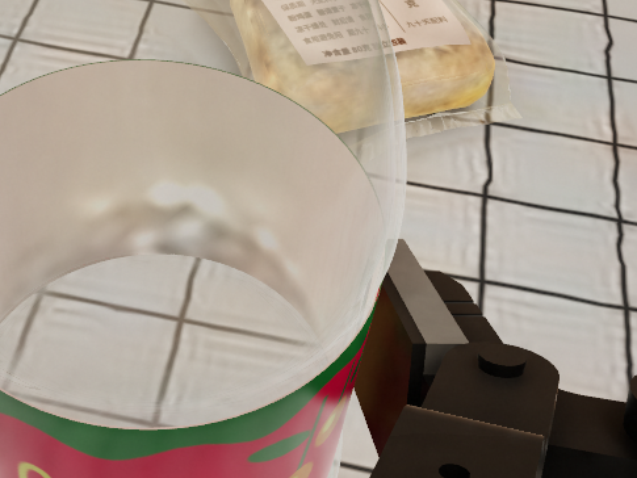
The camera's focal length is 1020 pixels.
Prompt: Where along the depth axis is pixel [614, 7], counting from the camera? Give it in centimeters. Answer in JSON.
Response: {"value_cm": 45.5}

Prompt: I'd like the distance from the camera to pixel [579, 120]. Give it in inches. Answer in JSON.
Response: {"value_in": 16.1}

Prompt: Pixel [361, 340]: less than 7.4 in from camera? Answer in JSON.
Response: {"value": true}

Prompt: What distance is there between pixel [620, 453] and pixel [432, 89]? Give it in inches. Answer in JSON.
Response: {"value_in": 11.0}

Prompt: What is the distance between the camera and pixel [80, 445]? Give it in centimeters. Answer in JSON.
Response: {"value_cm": 11.4}

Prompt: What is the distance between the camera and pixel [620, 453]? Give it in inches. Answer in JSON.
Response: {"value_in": 4.3}

